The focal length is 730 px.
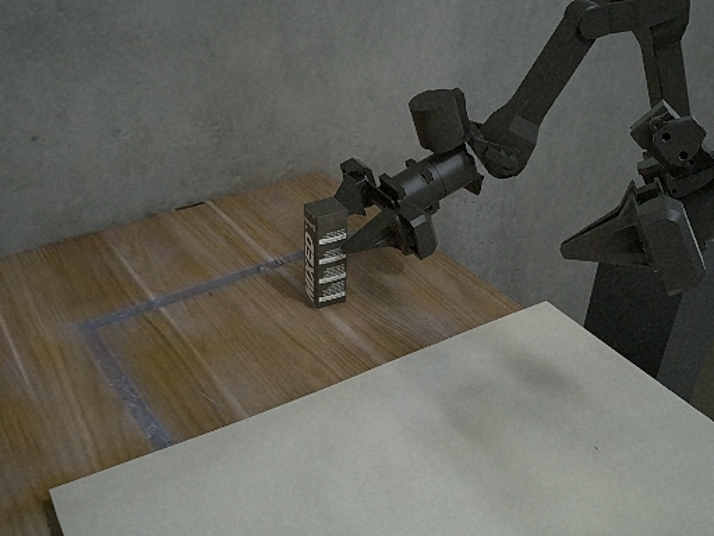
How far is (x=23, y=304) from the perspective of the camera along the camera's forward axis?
93.2 centimetres

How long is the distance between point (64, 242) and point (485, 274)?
95.1 cm

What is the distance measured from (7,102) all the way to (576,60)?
720 millimetres

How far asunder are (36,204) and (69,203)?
0.142 feet

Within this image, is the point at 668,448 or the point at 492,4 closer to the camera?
the point at 668,448

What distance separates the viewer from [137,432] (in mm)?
753

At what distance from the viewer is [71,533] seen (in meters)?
0.626

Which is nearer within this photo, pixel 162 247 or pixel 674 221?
pixel 674 221

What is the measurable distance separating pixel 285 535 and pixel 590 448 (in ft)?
1.014

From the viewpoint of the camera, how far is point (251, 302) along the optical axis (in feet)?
3.110

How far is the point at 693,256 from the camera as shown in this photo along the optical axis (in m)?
0.495

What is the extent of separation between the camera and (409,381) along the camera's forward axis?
0.805 metres

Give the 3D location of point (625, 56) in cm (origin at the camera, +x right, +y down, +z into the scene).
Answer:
(59.3, -46.7, 162.4)

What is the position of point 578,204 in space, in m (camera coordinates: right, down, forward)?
(0.532, -0.153, 1.769)

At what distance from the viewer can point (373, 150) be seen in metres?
1.332

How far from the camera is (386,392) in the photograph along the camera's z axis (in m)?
0.790

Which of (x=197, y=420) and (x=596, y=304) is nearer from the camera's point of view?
(x=197, y=420)
